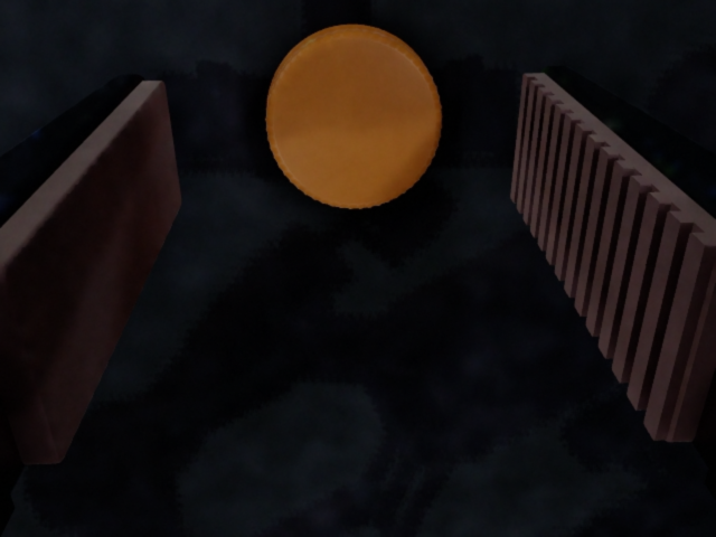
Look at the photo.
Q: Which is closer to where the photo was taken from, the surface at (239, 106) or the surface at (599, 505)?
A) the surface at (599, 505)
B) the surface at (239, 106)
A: B)
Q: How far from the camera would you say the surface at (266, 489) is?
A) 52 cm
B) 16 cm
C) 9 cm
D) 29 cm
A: B)
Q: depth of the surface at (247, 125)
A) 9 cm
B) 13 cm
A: B)
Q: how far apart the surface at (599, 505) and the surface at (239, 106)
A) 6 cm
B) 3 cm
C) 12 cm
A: C)
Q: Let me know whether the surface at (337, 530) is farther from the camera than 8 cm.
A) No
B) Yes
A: B)
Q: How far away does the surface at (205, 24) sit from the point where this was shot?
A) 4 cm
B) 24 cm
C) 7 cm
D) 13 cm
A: D)
